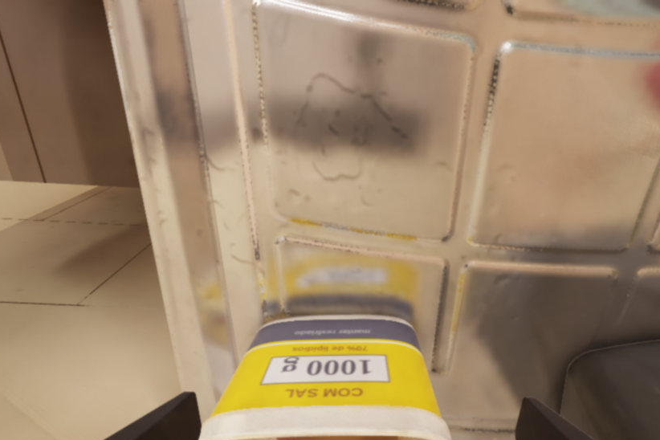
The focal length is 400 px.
**Question:** Work out how much the end effector should move sideways and vertically to point at the point at (605, 143). Measure in millimeters.
**Answer:** 147 mm right, 47 mm up

**Question:** Which side would I find the point at (617, 42) on relative to my fingers, left or right?
**Answer:** Right

**Question:** Tell me the sideways distance I'd have to cover to line up with the point at (628, 289). Measure in millimeters.
**Answer:** 191 mm right

**Question:** What's the along-axis gap between the gripper tips and the point at (605, 143) in millimeters?
**Answer:** 174 mm

**Question:** Suppose you drive the end effector forward by 420 mm. Would you still come up short of the point at (617, 42)?
**Answer:** No

**Question:** What is the depth gap between the gripper fingertips and the point at (628, 289), along the approach direction only in millimeters?
**Answer:** 179 mm

